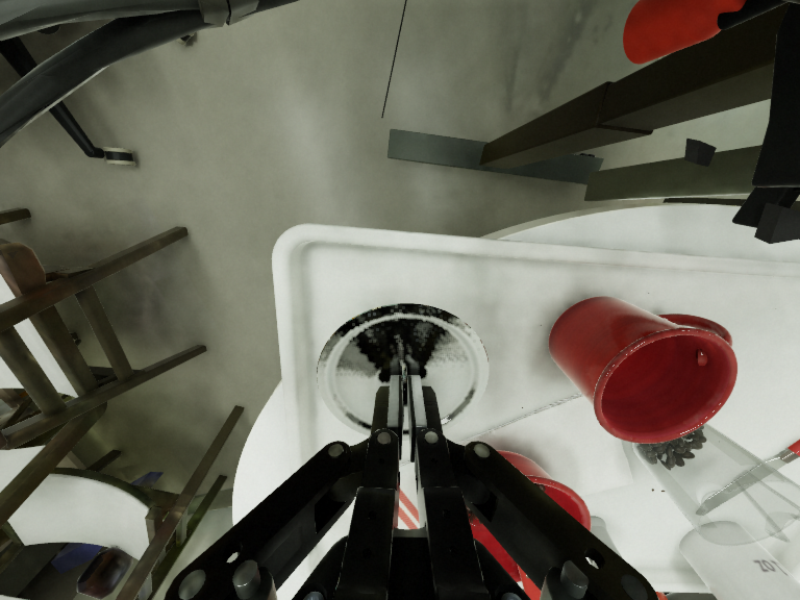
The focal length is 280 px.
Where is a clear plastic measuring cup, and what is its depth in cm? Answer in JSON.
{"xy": [734, 508], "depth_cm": 26.0}
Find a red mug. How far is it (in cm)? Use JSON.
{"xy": [667, 397], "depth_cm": 21.9}
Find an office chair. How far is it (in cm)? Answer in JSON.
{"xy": [63, 119], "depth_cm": 72.0}
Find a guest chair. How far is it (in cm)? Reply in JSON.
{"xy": [66, 494], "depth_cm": 81.2}
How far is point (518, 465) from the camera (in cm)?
27.3
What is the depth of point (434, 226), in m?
0.939
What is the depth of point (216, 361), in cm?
112.4
